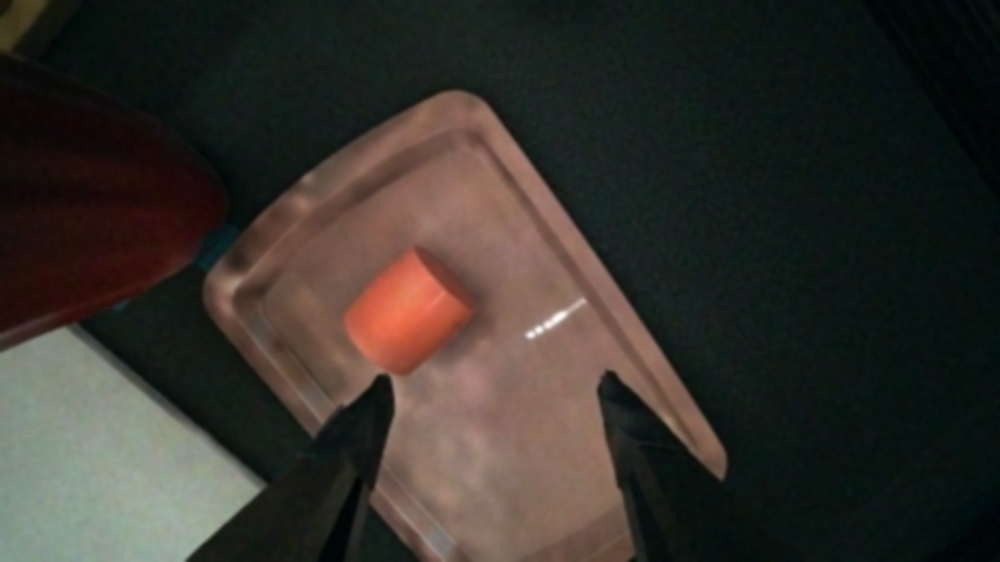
Relative to the gripper, how far over to the left or right is pixel (887, 391)? Roughly is fine. 8 in right, more or less.
What is the fingertip distance to pixel (106, 178)? Roughly is fine. 5 in.
from the fingertips, is pixel (747, 242) under 2.3 in away
Write 1 for yes and 0 for no. 0
